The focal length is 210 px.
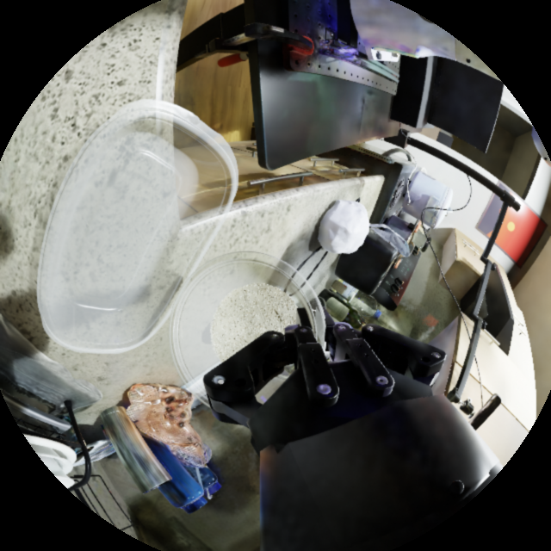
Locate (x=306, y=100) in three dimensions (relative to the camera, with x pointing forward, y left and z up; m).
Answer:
(0.230, -0.048, 0.266)

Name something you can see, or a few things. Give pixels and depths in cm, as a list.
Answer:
- clear oval tray (181,222): 21.0 cm
- plastic bag (164,421): 32.7 cm
- clear bowl (193,354): 18.0 cm
- tumbler (133,450): 21.6 cm

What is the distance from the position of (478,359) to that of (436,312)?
656 mm

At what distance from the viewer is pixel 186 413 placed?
1.223ft

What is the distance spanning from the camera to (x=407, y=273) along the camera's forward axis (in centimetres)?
107.0

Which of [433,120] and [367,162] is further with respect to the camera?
[367,162]

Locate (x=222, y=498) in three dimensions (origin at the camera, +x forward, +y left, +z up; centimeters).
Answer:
(34.1, 16.1, -68.0)

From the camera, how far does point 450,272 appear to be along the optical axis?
115.2 centimetres

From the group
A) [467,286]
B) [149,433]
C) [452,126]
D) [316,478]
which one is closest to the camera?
[316,478]

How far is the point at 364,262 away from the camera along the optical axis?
2.249 feet

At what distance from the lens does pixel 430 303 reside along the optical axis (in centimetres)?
108.6

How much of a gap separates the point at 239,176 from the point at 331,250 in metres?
0.296

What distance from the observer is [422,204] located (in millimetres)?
820

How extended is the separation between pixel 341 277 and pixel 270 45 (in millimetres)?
775

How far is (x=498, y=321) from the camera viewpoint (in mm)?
538

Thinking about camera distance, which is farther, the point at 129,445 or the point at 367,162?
the point at 367,162

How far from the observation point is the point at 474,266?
1.035m

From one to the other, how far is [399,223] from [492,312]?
71.9 centimetres
